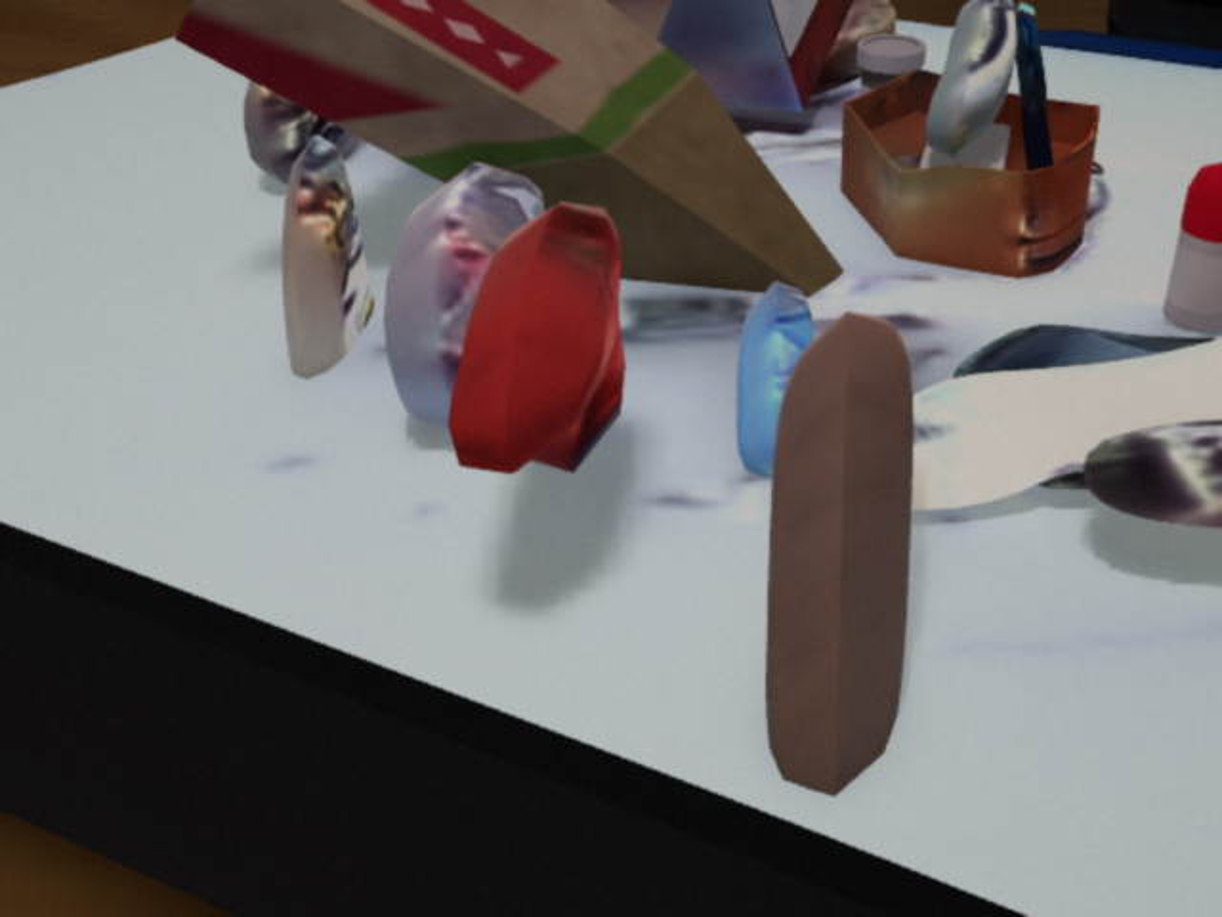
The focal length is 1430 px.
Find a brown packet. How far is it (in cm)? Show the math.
Position in the image: (846, 539)
Edge pixels: (829, 794), (848, 311)
Size in the image = sqrt((848 - 829)**2 + (794 - 311)**2) = 483 px
Actual size ~ 17.8 cm
Depth = focal length * actual size / size in the image = 1430 * 17.8 / 483 = 52.7 cm
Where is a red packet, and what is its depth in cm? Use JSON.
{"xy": [548, 287], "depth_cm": 53.4}
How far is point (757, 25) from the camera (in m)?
0.95
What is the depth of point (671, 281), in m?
0.79
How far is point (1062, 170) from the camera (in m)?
0.78
